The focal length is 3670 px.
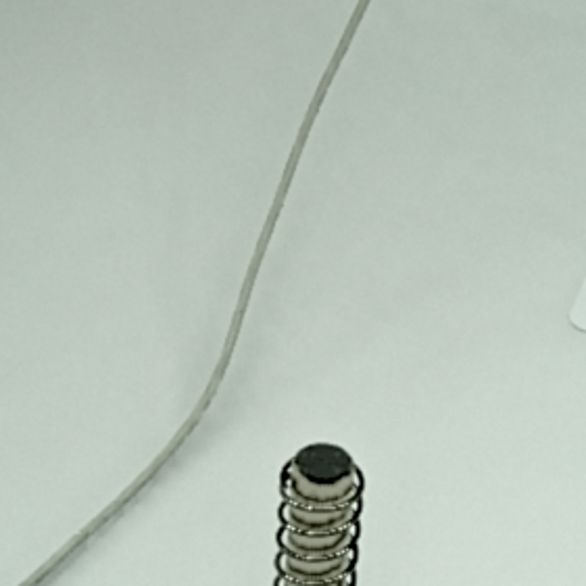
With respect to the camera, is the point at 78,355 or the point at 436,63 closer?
the point at 78,355

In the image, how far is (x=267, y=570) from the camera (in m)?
0.741

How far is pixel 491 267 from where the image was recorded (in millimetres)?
824

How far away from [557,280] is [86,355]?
0.358ft

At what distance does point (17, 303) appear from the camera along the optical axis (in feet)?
2.640

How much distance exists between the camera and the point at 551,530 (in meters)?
0.754

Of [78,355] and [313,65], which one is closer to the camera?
[78,355]

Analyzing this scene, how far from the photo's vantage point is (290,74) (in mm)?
880

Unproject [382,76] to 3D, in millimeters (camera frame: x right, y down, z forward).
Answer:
(22, -52, 881)

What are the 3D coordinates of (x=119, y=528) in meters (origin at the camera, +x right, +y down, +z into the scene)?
(-0.035, 0.048, 0.748)

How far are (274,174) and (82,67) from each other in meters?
0.061

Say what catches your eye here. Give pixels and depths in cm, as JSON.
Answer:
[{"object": "light grey cable", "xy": [65, 549], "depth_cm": 73.8}]

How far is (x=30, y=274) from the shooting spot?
0.813 m

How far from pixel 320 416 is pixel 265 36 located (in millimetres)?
143

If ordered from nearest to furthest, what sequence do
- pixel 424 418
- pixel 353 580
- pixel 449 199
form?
pixel 353 580 < pixel 424 418 < pixel 449 199

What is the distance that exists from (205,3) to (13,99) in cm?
6.3

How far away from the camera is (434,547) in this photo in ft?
2.456

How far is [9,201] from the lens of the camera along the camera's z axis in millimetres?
834
